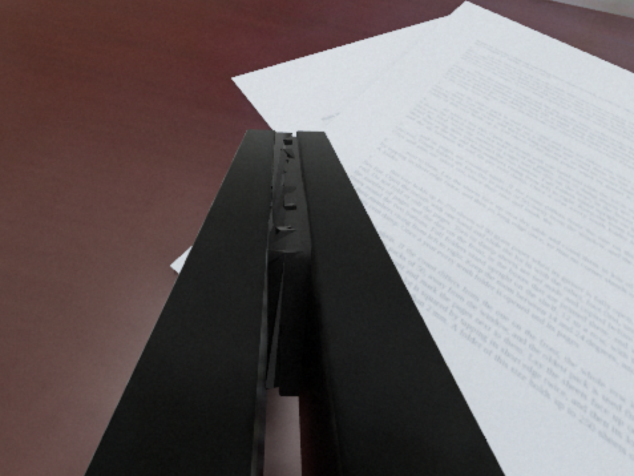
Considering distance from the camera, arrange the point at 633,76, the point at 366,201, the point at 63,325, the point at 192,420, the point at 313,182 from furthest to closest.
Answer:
the point at 633,76, the point at 366,201, the point at 63,325, the point at 313,182, the point at 192,420

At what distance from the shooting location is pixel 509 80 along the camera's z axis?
0.715ft

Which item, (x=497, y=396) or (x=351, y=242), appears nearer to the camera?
(x=351, y=242)

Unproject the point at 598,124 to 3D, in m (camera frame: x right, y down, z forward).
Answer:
(0.158, -0.068, 0.211)

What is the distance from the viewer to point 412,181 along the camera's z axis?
6.28 inches

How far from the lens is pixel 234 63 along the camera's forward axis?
0.603ft

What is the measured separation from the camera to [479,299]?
136 millimetres

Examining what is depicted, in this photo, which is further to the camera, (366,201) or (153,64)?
(153,64)

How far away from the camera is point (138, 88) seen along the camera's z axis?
159mm

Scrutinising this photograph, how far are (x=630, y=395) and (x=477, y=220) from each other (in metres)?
0.08

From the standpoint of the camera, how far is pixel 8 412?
0.290ft

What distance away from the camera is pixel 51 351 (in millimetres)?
98

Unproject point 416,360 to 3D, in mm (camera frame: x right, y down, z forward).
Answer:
(6, 8, 25)

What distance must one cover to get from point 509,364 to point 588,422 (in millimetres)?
27

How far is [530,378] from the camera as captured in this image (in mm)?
126

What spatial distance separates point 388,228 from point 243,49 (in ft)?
0.46

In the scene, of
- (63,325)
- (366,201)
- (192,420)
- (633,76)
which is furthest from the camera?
(633,76)

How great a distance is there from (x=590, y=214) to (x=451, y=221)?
71 mm

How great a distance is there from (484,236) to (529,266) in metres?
0.02

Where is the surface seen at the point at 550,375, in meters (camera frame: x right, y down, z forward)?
(0.077, 0.046, 0.128)

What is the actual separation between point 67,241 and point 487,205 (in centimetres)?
17.7

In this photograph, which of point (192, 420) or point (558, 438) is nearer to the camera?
point (192, 420)

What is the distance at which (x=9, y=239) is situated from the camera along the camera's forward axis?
0.361ft
